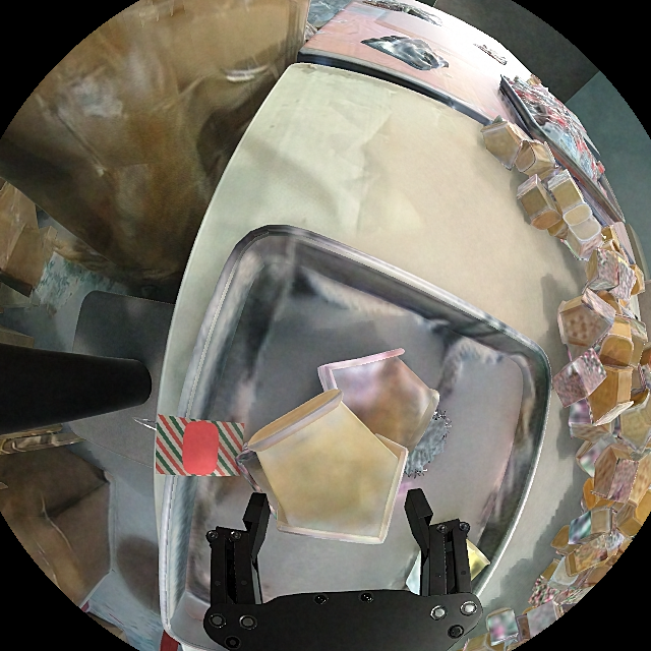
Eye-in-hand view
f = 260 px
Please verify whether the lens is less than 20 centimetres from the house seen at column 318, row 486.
yes
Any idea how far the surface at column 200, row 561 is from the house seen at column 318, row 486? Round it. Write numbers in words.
nineteen centimetres
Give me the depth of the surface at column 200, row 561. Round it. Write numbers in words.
fifteen centimetres
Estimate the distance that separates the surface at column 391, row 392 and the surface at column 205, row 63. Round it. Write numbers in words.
forty-two centimetres
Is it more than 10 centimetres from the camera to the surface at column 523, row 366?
yes
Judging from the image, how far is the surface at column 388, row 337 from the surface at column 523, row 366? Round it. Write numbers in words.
seventeen centimetres
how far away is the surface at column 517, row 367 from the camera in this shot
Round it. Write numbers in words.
twenty-three centimetres
